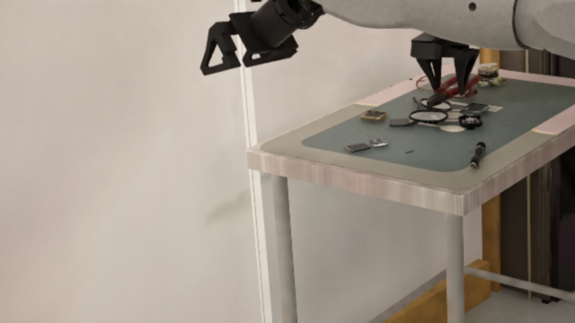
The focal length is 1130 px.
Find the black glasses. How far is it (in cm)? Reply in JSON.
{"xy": [444, 108], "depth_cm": 200.7}
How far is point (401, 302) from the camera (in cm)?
228.3
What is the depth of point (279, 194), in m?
1.911
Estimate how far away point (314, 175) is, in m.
1.801
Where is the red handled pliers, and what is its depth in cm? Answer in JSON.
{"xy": [443, 92], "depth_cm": 190.3}
